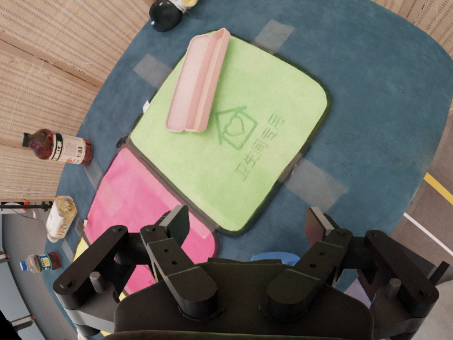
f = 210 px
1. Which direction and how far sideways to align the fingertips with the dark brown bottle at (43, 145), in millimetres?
I'd say 420 millimetres to the left.
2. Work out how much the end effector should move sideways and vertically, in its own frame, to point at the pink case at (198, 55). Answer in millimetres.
Aligning the claw with the pink case at (198, 55) in the gripper's frame takes 100 millimetres to the left and 201 millimetres up.
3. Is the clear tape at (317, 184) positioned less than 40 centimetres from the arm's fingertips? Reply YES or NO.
YES
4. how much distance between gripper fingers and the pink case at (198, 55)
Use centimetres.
Roughly 33.3 centimetres.
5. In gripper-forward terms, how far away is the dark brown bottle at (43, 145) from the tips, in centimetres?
13.7 centimetres or so.
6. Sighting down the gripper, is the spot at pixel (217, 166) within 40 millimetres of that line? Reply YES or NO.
NO
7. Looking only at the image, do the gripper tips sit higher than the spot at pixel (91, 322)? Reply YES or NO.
YES.
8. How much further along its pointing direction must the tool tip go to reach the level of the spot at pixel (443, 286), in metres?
That'd be 0.022 metres.
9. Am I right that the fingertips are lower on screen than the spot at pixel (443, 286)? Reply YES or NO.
NO.
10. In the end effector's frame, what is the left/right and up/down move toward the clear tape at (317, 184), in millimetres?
Go 101 millimetres to the right and 21 millimetres down.
